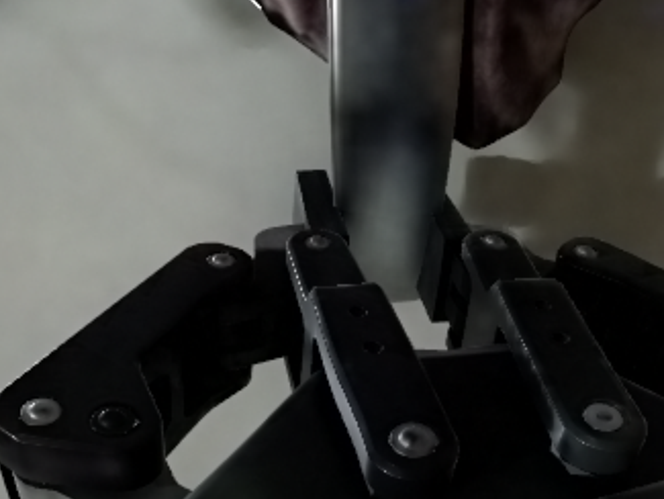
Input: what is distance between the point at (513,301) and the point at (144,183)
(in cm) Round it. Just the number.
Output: 14
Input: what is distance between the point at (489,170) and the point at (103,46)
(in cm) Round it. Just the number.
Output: 13
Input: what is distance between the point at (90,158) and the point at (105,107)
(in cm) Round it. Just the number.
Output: 2
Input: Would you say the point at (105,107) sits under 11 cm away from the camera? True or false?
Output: False
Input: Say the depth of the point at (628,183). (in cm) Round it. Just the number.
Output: 21
